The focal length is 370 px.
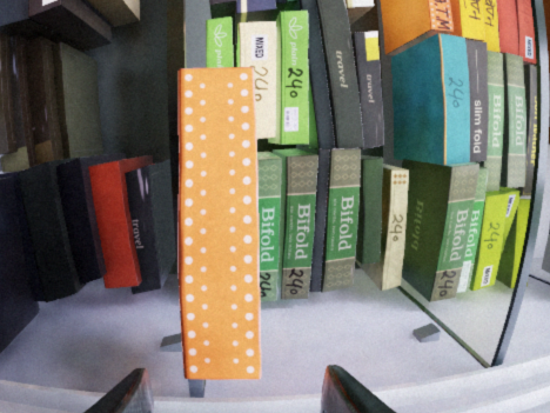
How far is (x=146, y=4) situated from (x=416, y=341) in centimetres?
46.1

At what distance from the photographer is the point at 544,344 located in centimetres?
24.4

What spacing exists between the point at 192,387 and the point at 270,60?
0.253m

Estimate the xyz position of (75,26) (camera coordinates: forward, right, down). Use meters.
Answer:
(0.277, -0.177, -0.171)

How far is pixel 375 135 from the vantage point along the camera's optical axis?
31.2cm

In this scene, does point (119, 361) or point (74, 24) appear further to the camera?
point (74, 24)

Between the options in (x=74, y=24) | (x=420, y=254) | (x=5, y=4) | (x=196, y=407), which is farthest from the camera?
(x=420, y=254)

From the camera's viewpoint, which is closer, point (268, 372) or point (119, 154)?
point (268, 372)

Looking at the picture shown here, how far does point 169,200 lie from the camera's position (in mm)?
397

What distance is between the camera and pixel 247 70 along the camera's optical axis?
130 mm

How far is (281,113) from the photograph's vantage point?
11.97 inches

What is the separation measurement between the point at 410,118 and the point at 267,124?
0.161 metres

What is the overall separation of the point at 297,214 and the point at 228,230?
192 millimetres

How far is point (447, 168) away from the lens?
0.985 feet

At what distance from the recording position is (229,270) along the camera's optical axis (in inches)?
4.90

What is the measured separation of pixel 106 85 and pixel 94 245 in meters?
0.221

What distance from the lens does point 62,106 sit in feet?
0.997

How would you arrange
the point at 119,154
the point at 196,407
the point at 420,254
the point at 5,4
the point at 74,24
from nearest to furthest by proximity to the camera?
the point at 196,407 < the point at 5,4 < the point at 74,24 < the point at 420,254 < the point at 119,154

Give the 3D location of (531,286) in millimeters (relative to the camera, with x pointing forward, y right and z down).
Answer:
(379, 326, 91)

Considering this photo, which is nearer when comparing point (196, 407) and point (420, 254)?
point (196, 407)

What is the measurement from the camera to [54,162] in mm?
261

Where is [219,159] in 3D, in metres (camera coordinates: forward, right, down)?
(0.127, -0.019, -0.016)

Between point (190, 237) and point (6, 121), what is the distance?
0.828 ft
